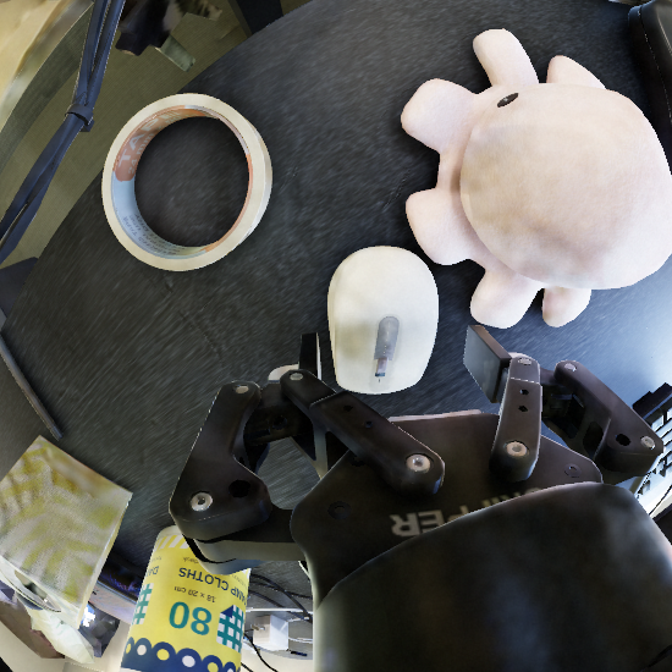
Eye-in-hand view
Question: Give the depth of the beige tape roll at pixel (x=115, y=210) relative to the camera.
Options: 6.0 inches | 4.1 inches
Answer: 6.0 inches

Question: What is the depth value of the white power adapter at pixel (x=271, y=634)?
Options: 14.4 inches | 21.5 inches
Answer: 14.4 inches

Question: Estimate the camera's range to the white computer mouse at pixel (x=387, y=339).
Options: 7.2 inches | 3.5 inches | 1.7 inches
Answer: 7.2 inches

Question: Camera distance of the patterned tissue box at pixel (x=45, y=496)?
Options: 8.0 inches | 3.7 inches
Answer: 8.0 inches

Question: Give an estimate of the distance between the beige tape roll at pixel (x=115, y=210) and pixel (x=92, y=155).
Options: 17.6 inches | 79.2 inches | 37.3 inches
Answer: 37.3 inches

